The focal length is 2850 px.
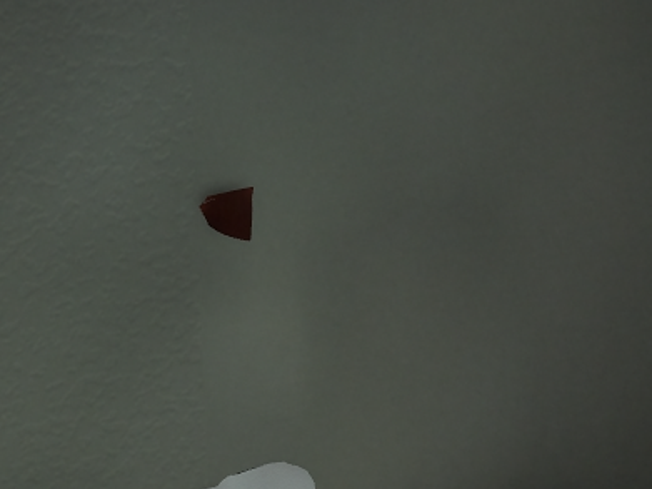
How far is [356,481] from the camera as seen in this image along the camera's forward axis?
2083 millimetres

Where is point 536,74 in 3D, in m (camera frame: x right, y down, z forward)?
(0.149, -0.121, 2.033)

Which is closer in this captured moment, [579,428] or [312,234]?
[312,234]

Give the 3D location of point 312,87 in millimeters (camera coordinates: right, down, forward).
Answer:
(-9, -107, 1947)

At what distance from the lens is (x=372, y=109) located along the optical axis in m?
1.976

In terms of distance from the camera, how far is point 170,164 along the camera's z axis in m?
1.913

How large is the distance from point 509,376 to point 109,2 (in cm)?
46.3

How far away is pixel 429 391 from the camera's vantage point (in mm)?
2087

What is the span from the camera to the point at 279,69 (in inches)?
75.94

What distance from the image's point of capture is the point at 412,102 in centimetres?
199.1

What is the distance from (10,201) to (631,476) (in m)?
0.600

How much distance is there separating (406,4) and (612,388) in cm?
38.2

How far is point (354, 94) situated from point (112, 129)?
0.183 m

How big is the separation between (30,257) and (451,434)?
389mm

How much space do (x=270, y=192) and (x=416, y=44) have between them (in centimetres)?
14.4

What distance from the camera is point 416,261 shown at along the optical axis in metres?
2.040

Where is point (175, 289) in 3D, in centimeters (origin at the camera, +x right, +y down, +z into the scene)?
(-10.3, 3.1, 195.0)

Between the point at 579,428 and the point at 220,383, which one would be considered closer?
the point at 220,383

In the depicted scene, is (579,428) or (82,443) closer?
(82,443)

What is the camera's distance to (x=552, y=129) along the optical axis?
2.057m

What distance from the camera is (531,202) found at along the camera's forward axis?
2.071 metres
